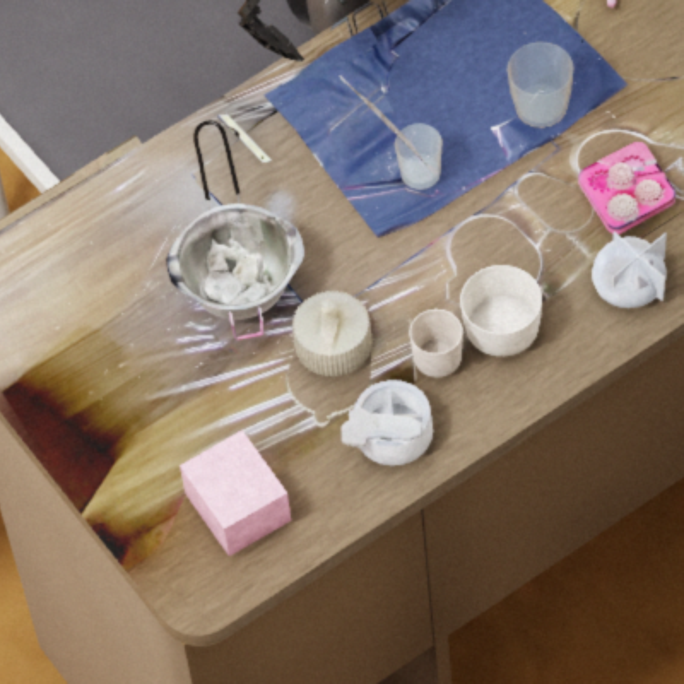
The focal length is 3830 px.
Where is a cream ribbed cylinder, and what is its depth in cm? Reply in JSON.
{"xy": [332, 334], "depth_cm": 406.0}
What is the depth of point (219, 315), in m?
4.12
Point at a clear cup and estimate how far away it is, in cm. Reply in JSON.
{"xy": [544, 64], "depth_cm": 422.0}
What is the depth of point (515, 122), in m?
4.23
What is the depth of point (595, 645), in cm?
470.3
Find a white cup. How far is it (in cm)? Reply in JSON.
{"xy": [515, 308], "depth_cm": 410.6}
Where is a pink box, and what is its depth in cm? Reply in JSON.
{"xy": [224, 472], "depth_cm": 397.6}
